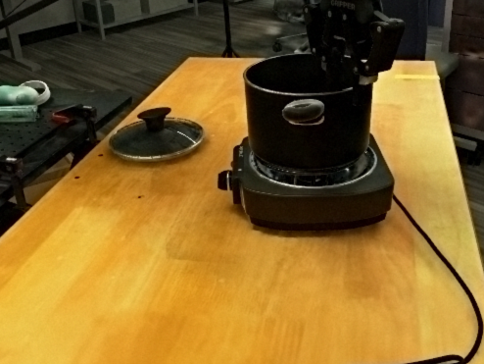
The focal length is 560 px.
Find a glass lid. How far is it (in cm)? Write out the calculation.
Location: (159, 144)
Opposite edges: (108, 144), (200, 126)
Span in the image = sqrt((200 - 108)**2 + (144 - 126)**2) = 94 px
Physical span ~ 16.5 cm
Depth = focal length * physical span / span in the image = 560 * 16.5 / 94 = 98.3 cm
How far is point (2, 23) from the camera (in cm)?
143.3
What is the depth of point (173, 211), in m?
0.79
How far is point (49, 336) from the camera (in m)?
0.58
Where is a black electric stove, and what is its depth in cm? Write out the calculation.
Location: (335, 202)
Opposite edges: (217, 185), (394, 181)
Span in the image = sqrt((394 - 217)**2 + (185 - 181)**2) = 177 px
Physical span ~ 22.3 cm
Depth = focal length * physical span / span in the image = 560 * 22.3 / 177 = 70.6 cm
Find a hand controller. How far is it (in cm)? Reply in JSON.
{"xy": [23, 96], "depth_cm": 116.8}
